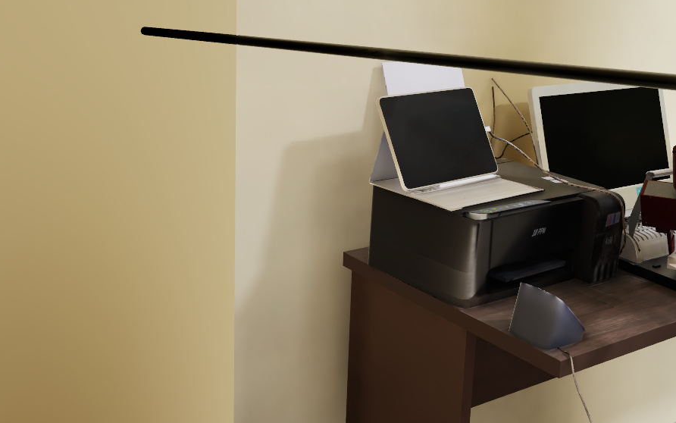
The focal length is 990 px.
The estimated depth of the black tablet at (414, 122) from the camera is 6.1 ft.
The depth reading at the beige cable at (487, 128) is 6.5 ft.
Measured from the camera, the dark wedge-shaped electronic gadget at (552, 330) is 5.3 ft away.
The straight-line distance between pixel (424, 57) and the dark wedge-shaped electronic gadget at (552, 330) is 1.7 ft.
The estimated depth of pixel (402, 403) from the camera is 6.4 ft.
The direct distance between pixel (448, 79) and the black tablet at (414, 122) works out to 0.9 ft.
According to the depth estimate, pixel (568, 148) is 7.3 ft from the camera.
